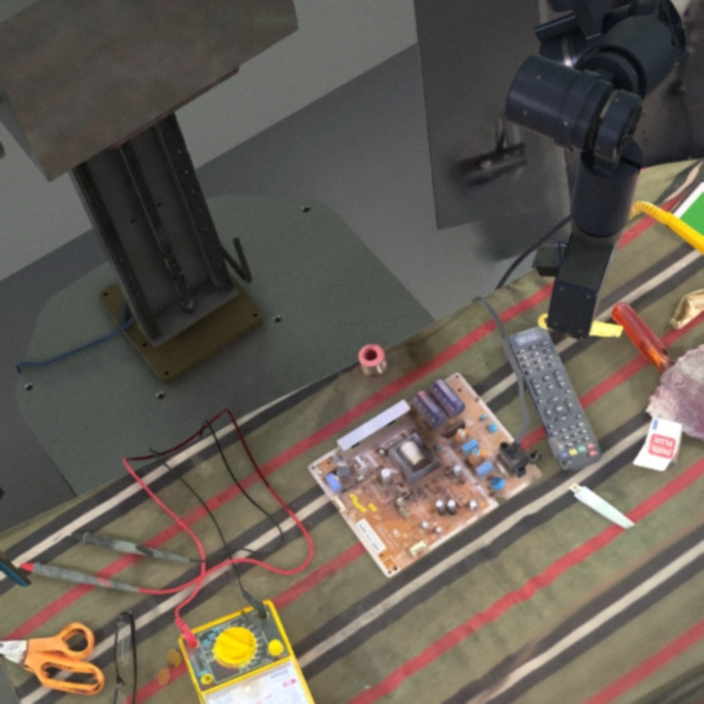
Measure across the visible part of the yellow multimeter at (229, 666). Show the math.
Real span: about 10.1 cm
Edge pixels: (192, 681), (289, 643)
Span in the image = sqrt((289 - 192)^2 + (681 - 643)^2) = 104 px
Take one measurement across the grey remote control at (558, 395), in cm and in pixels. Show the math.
Real span: about 4.5 cm
Edge pixels: (534, 406), (573, 390)
Span in the image = sqrt((573 - 534)^2 + (406 - 390)^2) = 42 px
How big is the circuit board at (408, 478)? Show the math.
Real span: about 19.7 cm
Edge pixels: (346, 521), (498, 419)
Span in the image = sqrt((498 - 346)^2 + (521 - 419)^2) = 183 px
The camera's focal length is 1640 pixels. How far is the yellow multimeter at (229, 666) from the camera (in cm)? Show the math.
Distance = focal length * real span / span in the image = 1640 * 10.1 / 104 = 159.3 cm
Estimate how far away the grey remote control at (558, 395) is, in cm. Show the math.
Distance = focal length * real span / span in the image = 1640 * 4.5 / 42 = 175.7 cm
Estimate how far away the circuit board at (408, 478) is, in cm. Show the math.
Distance = focal length * real span / span in the image = 1640 * 19.7 / 183 = 176.5 cm
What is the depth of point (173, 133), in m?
2.00
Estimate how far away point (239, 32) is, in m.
1.58
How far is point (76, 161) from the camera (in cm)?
156.6
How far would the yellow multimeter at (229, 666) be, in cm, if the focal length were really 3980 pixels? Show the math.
Distance = focal length * real span / span in the image = 3980 * 10.1 / 104 = 386.5 cm
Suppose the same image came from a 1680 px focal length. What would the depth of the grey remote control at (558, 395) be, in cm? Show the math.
Distance = focal length * real span / span in the image = 1680 * 4.5 / 42 = 180.0 cm
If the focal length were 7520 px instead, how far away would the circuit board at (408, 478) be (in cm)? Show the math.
Distance = focal length * real span / span in the image = 7520 * 19.7 / 183 = 809.5 cm
